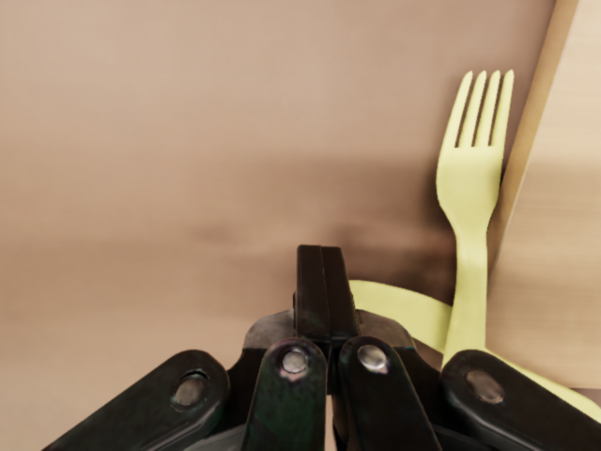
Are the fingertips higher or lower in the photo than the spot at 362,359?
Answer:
Higher
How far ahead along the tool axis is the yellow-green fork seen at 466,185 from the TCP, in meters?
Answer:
0.036 m
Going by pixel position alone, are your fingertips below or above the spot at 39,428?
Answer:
Above
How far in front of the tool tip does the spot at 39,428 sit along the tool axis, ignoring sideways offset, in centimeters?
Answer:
2.1 cm
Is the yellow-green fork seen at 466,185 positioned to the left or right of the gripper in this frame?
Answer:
Right
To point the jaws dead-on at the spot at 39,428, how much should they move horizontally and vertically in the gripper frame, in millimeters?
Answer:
Left: 173 mm; down: 140 mm
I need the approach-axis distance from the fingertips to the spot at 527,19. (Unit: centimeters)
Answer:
4.9 cm
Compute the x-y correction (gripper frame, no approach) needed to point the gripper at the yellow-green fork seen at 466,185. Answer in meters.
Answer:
Right: 0.062 m; up: 0.018 m
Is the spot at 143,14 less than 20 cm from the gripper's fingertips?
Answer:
Yes
